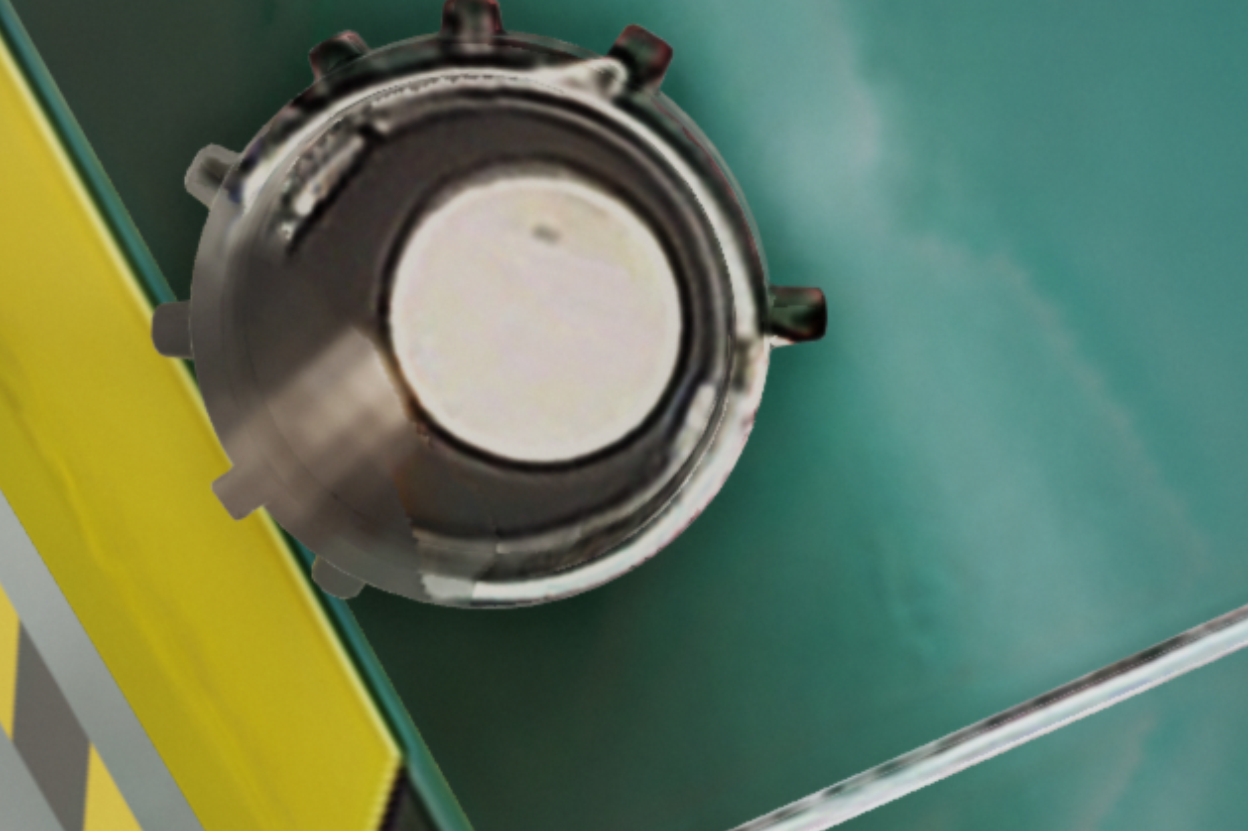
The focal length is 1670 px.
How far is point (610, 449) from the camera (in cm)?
14.5
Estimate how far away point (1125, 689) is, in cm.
15.0
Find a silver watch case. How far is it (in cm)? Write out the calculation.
Position in the image: (518, 209)
Endpoints: (309, 52), (628, 571)
Apparent size = sqrt((628 - 309)^2 + (571 - 52)^2) = 609 px
Real size ≈ 4.9 cm
Depth = focal length * real size / apparent size = 1670 * 4.9 / 609 = 13.4 cm
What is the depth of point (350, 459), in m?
0.146
